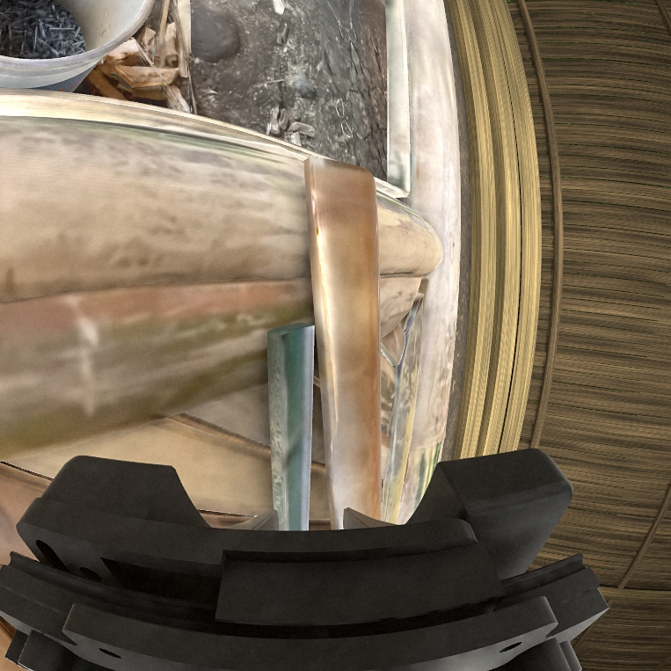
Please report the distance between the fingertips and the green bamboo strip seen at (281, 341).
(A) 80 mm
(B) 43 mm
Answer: (A) 80 mm
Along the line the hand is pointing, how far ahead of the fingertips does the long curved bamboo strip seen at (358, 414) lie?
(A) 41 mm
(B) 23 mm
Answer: (A) 41 mm
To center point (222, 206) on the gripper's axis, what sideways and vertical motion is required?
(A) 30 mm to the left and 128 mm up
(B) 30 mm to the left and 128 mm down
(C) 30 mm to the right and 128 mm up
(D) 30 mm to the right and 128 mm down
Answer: (A) 30 mm to the left and 128 mm up
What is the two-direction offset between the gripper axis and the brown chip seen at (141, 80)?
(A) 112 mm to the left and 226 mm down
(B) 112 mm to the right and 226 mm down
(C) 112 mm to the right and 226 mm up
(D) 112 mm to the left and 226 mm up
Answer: (D) 112 mm to the left and 226 mm up
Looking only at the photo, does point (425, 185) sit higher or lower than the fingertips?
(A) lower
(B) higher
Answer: (B) higher
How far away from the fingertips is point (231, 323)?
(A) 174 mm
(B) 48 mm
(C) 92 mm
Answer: (C) 92 mm
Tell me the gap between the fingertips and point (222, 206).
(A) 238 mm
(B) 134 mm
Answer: (B) 134 mm
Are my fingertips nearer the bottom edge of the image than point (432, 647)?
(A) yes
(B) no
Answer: (B) no
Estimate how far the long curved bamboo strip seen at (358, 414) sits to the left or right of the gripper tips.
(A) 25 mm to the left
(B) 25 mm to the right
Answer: (B) 25 mm to the right
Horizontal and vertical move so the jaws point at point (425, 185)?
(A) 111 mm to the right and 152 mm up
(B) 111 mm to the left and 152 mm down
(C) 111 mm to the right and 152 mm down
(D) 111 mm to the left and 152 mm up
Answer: (A) 111 mm to the right and 152 mm up
